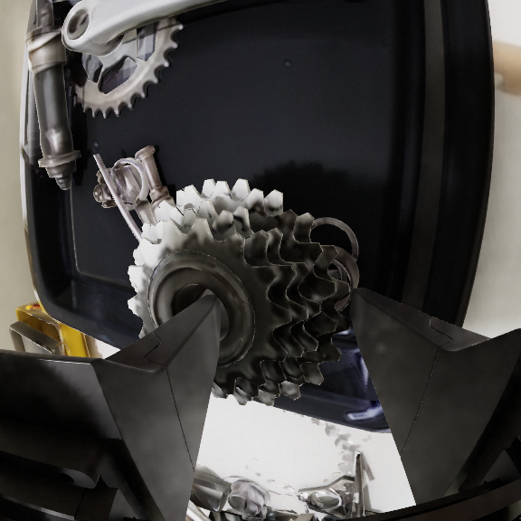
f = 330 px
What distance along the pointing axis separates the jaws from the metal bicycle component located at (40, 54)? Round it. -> Approx. 11 cm.
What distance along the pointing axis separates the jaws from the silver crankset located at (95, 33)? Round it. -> Approx. 9 cm.
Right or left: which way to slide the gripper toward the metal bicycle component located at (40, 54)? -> Left.
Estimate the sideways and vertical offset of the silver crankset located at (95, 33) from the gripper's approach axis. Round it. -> Left 11 cm and up 13 cm.
